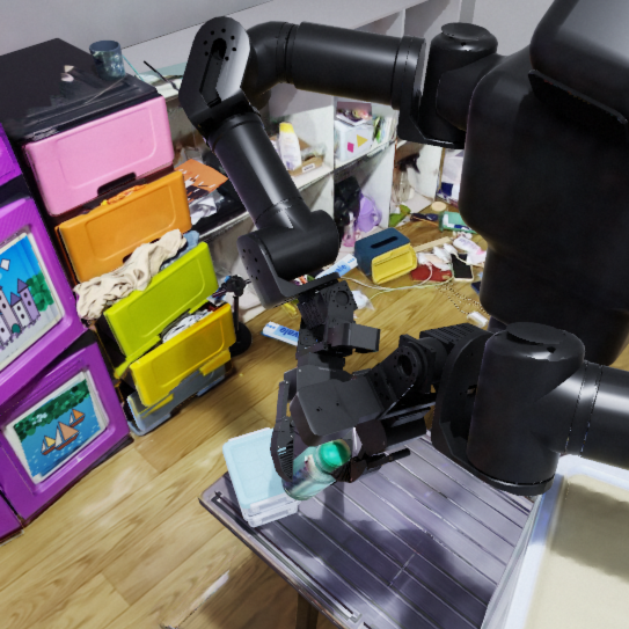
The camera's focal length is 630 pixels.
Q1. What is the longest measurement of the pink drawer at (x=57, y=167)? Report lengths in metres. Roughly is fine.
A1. 0.3 meters.

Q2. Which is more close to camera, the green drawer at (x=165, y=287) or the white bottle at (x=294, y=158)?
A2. The green drawer.

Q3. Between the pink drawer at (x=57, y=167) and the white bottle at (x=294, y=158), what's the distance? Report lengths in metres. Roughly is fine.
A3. 0.9 meters.

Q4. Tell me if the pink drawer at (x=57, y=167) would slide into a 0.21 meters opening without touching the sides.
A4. Yes.

